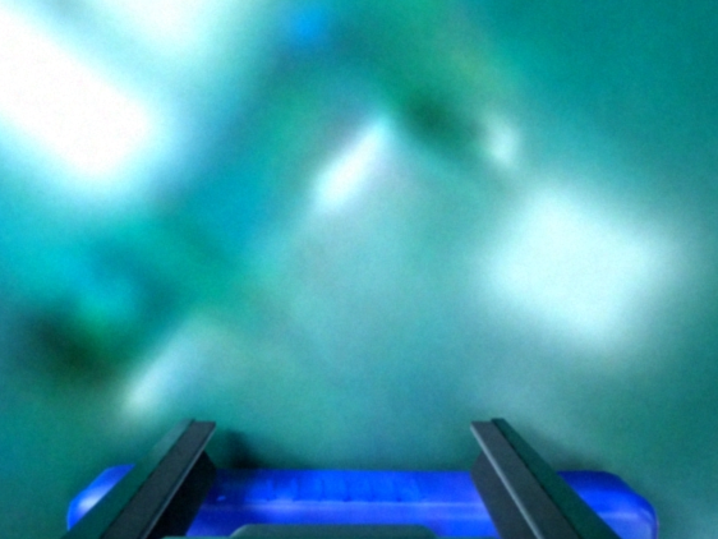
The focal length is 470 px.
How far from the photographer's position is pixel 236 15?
0.17 m

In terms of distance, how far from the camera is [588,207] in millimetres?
175

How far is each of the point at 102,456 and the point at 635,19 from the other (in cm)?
25.3

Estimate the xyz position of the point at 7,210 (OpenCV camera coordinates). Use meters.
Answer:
(-0.129, -0.022, 0.169)

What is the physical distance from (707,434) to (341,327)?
0.14m

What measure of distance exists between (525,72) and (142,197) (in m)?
0.15

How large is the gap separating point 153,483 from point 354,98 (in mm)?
137

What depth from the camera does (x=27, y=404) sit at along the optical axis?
17.5cm

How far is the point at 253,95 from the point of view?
168mm

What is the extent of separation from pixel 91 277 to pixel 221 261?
0.05 m

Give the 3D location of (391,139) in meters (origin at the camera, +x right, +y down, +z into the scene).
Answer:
(0.012, -0.047, 0.171)

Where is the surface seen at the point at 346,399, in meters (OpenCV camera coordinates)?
(-0.005, 0.049, 0.178)

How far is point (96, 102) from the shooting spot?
0.17 meters

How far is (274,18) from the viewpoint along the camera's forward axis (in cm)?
16.6

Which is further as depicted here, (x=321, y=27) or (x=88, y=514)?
(x=321, y=27)

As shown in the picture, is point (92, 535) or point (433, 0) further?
point (433, 0)

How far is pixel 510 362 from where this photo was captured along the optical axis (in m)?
0.18

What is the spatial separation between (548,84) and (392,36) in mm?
59

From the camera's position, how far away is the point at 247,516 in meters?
0.16

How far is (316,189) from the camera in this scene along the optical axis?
0.17 m

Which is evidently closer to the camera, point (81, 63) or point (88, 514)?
point (88, 514)
